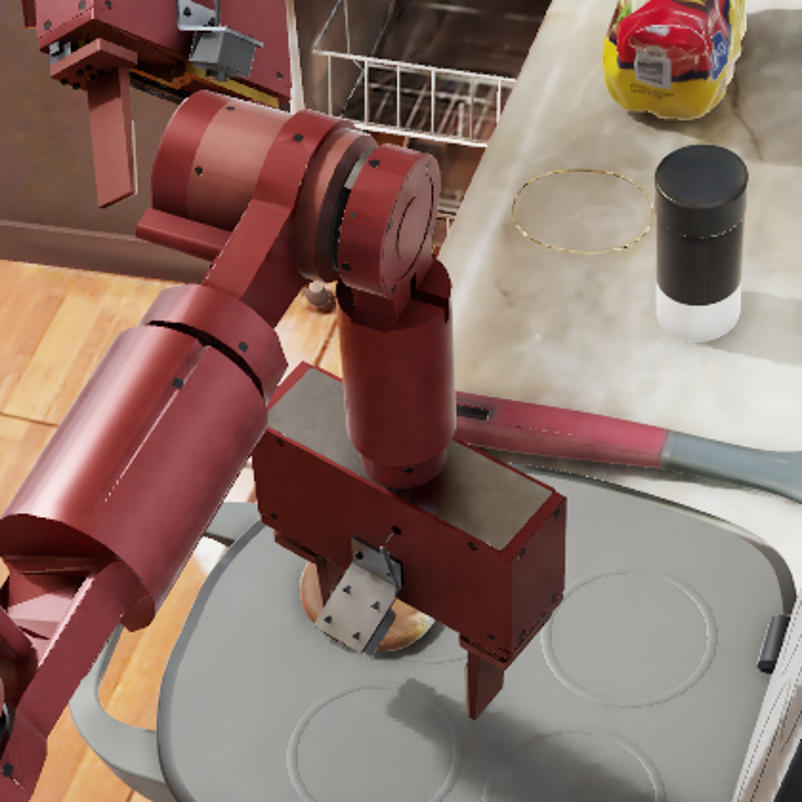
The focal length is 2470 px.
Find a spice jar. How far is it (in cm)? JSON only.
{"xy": [701, 308], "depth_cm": 138.4}
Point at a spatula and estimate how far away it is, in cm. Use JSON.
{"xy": [524, 422], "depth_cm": 136.9}
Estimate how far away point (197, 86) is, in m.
1.278
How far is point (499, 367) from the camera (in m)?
1.419
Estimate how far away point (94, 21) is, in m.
1.205
